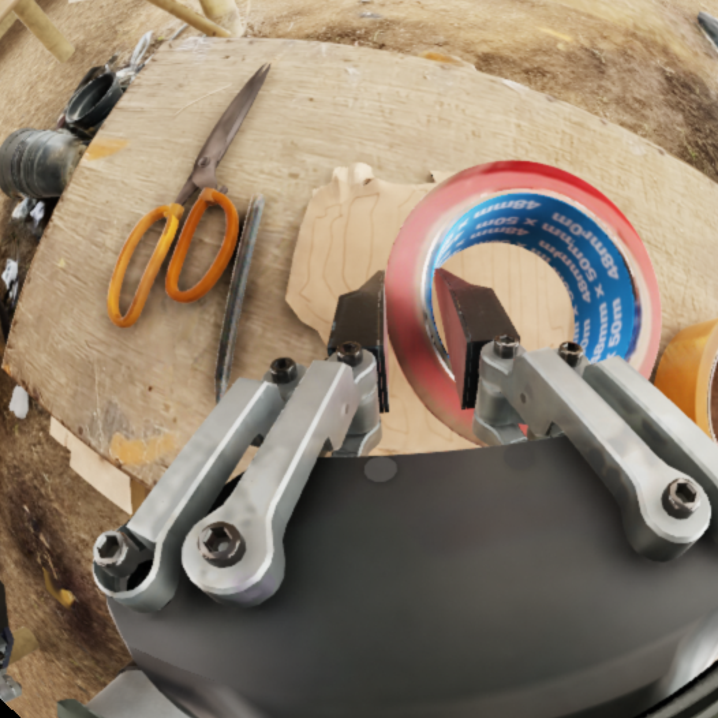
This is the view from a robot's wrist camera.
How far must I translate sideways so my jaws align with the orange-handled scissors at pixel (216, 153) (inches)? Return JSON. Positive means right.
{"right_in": -4.9}
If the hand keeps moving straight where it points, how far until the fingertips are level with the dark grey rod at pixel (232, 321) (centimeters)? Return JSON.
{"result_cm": 4.4}
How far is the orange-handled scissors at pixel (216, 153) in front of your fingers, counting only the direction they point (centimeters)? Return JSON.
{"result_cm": 12.2}
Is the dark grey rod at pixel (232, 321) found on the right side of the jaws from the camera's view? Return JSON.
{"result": false}
